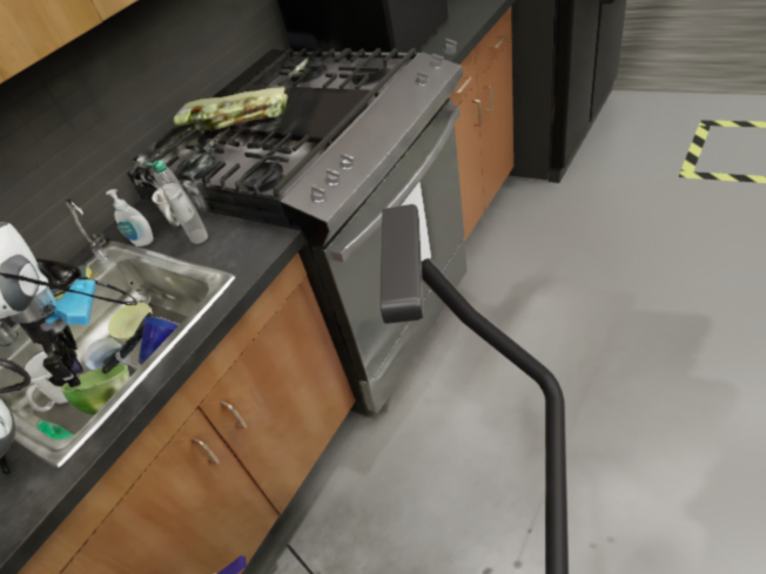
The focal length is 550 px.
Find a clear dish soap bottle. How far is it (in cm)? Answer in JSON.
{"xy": [165, 176], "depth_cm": 130.2}
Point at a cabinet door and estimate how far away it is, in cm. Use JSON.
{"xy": [307, 380], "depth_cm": 161.7}
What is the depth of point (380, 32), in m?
1.764
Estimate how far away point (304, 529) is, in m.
1.773
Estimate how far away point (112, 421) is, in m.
1.090
